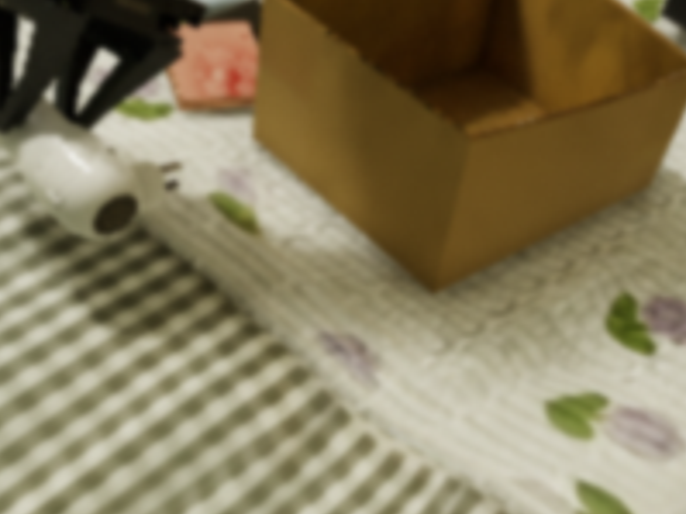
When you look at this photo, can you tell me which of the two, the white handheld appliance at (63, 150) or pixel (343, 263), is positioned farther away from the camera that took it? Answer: pixel (343, 263)
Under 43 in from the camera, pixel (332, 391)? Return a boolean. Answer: True
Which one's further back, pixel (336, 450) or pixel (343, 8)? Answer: pixel (343, 8)
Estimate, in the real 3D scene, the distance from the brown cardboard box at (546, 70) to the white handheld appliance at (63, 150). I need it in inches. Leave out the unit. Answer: 15.3
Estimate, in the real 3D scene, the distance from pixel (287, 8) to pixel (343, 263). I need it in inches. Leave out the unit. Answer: 6.1
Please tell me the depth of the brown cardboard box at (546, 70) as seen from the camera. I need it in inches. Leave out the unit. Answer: 31.7
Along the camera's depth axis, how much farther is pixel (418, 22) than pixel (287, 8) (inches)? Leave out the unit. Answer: 4.7
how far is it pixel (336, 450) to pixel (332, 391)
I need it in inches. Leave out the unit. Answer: 1.5
